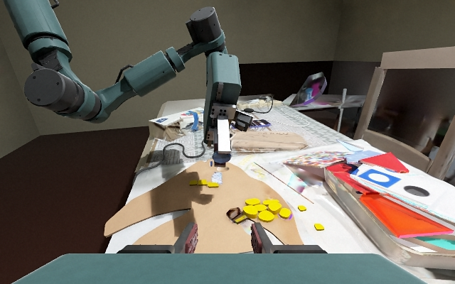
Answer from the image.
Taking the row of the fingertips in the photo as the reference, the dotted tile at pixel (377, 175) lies above it.
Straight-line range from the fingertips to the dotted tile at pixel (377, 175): 14 in.
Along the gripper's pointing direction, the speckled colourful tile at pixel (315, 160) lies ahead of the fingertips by 13 in.
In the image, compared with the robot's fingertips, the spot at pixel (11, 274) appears lower.
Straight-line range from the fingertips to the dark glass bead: 5 in.
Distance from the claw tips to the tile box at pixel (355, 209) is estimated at 12 in.
